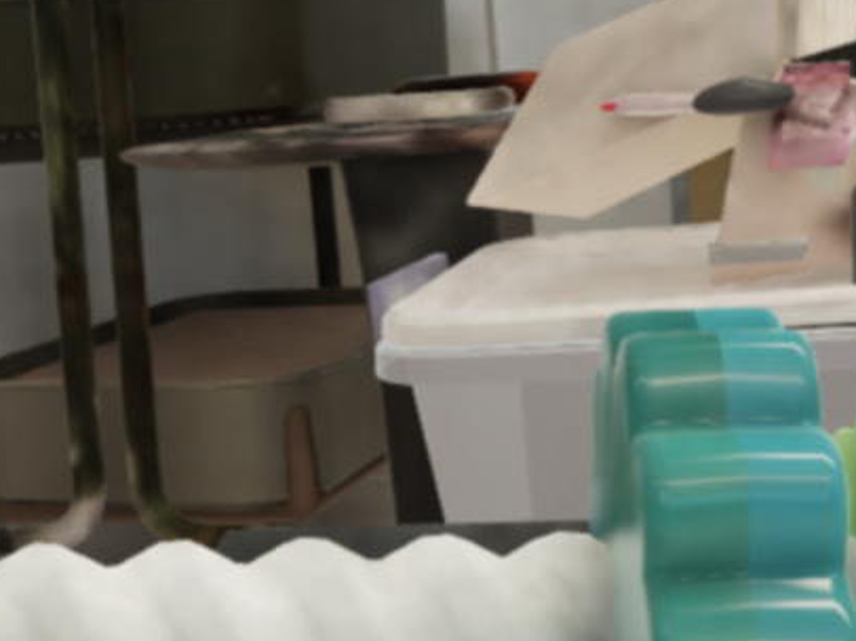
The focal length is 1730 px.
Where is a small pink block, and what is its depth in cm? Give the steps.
Pixel: (823, 104)
Edge pixels: (769, 117), (853, 113)
Span in the image = sqrt((853 - 769)**2 + (117 - 113)**2) = 84 px
True span ~ 3.8 cm
Distance = focal length * true span / span in the image = 1730 * 3.8 / 84 = 78.3 cm
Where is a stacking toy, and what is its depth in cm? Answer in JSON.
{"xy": [47, 633], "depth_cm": 26.8}
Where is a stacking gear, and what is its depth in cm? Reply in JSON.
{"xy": [692, 568], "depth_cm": 24.8}
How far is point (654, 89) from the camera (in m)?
0.814
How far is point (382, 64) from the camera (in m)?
1.371
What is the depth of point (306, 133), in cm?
105.6
